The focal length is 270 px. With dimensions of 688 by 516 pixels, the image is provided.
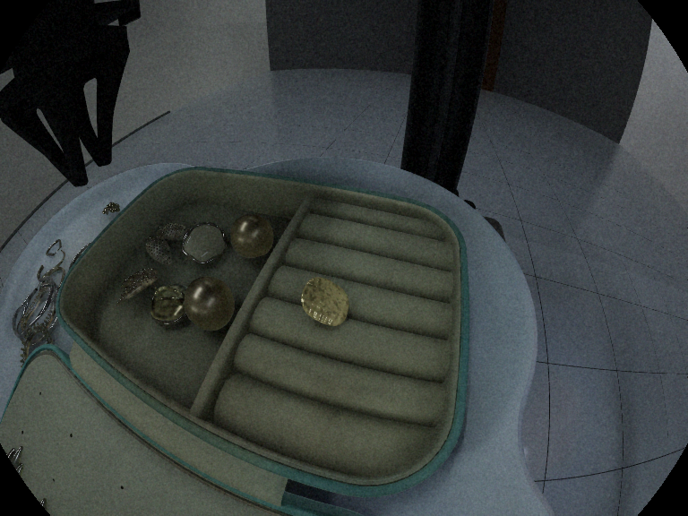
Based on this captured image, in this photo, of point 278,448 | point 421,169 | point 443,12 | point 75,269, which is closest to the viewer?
point 278,448

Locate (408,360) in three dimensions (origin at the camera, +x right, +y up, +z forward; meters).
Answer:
(0.018, -0.028, 0.069)

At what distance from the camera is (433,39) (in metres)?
0.25

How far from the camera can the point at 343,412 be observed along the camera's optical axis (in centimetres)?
6.2

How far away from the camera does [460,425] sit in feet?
0.17

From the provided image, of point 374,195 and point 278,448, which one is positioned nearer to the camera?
point 278,448

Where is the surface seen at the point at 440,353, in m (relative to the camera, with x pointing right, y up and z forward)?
(0.027, -0.027, 0.070)

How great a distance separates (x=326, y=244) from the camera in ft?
0.33

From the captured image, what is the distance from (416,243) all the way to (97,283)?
148 mm

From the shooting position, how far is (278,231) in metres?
0.13

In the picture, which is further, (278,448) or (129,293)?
(129,293)

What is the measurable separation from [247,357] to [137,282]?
0.07 m

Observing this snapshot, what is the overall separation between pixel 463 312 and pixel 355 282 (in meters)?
0.04

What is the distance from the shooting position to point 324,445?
0.177 feet

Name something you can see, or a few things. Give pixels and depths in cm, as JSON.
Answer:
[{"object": "white silver rimmed earring", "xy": [201, 247], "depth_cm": 10.8}, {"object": "open jewelry box", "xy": [385, 385], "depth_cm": 6.4}, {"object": "beaded hoop", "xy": [50, 339], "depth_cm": 7.6}, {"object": "pearl earring", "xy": [211, 297], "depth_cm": 8.1}, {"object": "gold textured earring", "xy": [319, 303], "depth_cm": 7.4}]

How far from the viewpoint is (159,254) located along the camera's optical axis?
0.11 m

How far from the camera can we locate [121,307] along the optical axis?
9.2cm

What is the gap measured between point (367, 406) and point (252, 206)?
0.11 m
